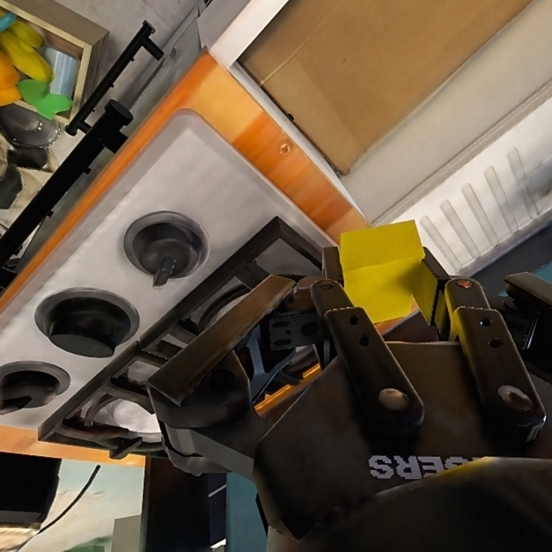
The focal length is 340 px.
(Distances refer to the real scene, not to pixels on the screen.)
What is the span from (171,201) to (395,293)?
0.129 metres

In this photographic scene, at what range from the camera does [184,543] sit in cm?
35.9

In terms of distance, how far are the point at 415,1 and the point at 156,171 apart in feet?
0.722

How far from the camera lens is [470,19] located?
0.248m

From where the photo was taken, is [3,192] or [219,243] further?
[3,192]

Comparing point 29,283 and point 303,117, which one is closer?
point 29,283

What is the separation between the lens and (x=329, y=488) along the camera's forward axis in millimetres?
62

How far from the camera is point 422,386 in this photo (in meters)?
0.081

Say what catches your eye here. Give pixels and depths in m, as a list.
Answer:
- stove knob (91, 333): 0.221 m

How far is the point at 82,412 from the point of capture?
0.310 meters

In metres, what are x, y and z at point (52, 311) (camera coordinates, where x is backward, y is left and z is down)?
(-0.219, 0.135, 0.021)

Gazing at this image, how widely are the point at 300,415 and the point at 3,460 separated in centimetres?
64.9

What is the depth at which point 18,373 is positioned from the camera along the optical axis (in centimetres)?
25.3

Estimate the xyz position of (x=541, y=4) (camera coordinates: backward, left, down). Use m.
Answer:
(-0.245, -0.207, -0.211)

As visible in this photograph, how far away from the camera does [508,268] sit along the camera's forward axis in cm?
28.6

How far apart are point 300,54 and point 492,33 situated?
164 millimetres

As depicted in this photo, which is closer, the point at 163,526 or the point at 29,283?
the point at 29,283

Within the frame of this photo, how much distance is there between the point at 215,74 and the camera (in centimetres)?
16.5
